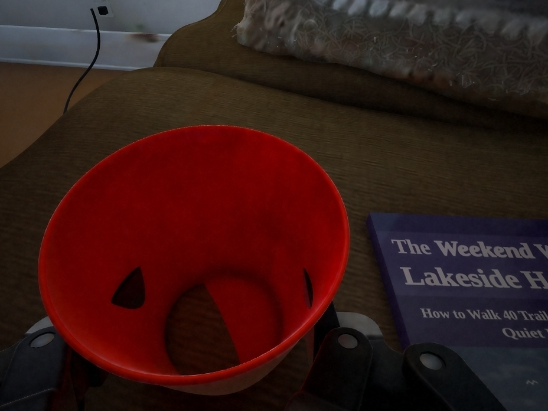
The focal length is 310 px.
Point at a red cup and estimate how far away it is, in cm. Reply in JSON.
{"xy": [277, 198], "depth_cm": 11.7}
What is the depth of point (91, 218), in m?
0.091
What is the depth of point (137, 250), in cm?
11.5
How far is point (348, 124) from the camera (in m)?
0.292
